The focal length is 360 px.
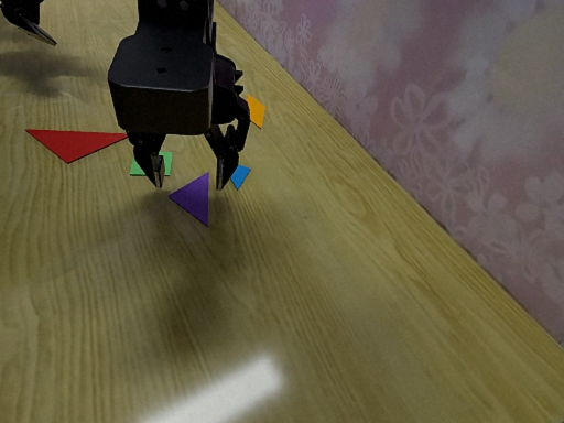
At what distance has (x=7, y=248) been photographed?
1.040ft

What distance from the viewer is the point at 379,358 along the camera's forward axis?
0.30 m

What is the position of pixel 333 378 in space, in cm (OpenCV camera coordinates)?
(4.0, 12.9, 28.1)

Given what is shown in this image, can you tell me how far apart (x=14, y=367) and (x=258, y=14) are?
0.67 m

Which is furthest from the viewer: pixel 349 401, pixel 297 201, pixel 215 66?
pixel 297 201

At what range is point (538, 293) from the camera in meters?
0.34

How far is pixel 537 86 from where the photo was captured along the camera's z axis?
30.2cm

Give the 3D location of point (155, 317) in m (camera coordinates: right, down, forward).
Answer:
(-0.102, 0.086, 0.293)

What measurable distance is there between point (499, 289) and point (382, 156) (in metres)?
0.21

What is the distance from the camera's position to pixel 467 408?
28.1 centimetres

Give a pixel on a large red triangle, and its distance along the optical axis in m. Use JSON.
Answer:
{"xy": [57, 140], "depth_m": 0.422}

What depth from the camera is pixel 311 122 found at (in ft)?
1.77

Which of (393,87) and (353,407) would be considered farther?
(393,87)

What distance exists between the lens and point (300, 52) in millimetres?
594

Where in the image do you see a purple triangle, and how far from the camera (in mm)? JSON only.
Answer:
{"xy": [197, 204], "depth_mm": 385}

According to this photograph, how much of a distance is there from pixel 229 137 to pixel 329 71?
267 mm

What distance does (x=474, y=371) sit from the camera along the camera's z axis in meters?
0.30

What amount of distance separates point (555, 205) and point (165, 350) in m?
0.34
